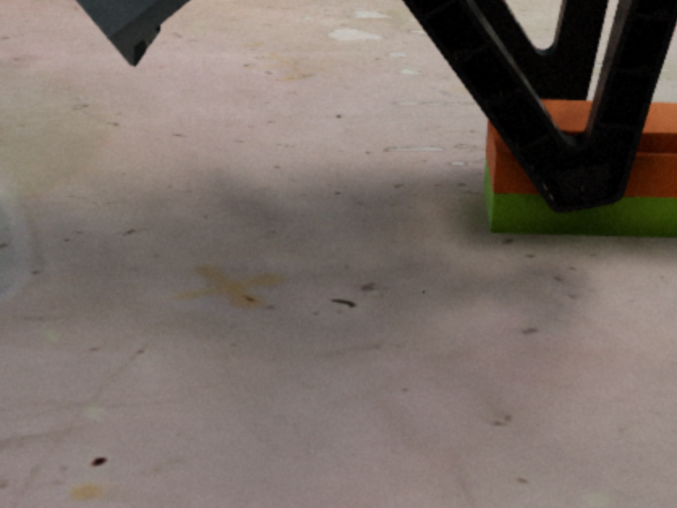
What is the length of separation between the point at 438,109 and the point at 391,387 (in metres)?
0.180

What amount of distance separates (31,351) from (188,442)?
47mm

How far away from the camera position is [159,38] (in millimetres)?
495

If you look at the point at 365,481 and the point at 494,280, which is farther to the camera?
the point at 494,280

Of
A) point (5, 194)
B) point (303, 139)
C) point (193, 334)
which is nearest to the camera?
point (193, 334)

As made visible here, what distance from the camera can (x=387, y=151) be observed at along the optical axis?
378 millimetres

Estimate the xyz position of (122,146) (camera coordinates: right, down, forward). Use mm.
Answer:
(-59, -30, 379)

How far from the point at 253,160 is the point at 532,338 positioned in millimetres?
123

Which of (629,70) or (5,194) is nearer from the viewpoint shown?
(629,70)

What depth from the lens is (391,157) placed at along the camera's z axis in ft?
1.224

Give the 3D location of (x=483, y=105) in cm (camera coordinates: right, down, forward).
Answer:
(3.0, -3.1, 28.8)

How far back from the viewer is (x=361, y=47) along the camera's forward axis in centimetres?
48.6

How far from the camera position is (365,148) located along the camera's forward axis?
0.381 metres

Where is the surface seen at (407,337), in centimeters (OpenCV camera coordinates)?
(1.4, 1.6, 27.1)

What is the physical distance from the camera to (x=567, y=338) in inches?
10.65

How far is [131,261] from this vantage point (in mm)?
304

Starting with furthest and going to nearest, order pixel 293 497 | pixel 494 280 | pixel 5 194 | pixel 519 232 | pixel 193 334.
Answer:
pixel 5 194
pixel 519 232
pixel 494 280
pixel 193 334
pixel 293 497

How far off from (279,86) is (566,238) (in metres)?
0.146

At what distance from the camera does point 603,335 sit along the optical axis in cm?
27.2

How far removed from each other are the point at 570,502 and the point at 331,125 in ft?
0.664

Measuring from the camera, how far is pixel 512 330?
27.4cm

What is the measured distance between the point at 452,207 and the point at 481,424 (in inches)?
4.22

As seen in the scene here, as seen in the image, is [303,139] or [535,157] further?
[303,139]
